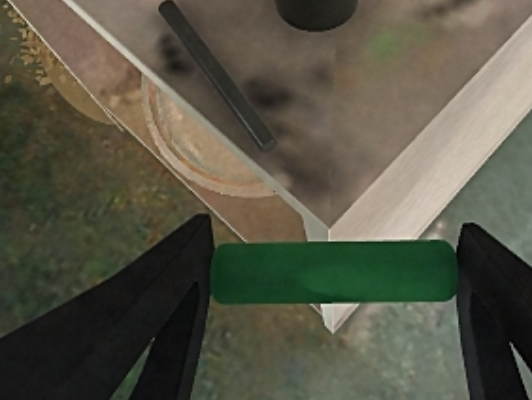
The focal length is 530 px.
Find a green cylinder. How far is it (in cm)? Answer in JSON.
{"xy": [423, 268], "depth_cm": 11.4}
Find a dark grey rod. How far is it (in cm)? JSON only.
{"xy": [238, 106], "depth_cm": 25.5}
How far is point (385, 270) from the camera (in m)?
0.114
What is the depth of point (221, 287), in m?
0.114
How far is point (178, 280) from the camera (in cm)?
9.2
